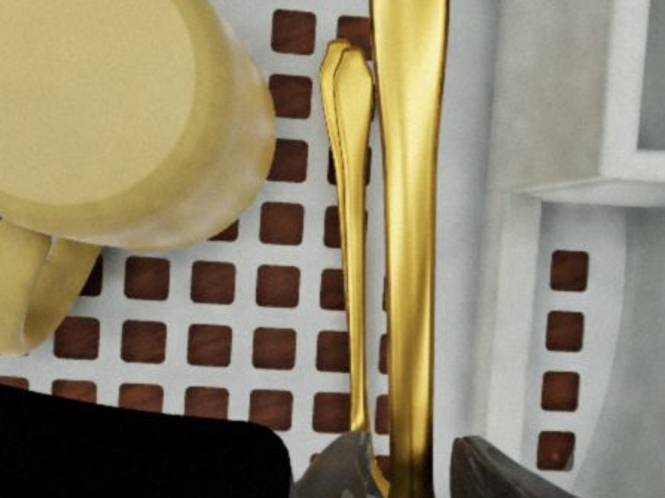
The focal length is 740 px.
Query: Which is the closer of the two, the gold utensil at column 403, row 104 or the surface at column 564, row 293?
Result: gold utensil at column 403, row 104
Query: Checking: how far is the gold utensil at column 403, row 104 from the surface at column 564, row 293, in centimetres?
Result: 16.7
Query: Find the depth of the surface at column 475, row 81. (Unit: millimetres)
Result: 260
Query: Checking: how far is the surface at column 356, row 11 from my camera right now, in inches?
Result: 10.1
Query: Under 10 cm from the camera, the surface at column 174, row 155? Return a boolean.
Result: false
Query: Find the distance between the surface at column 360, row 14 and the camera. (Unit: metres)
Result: 0.257
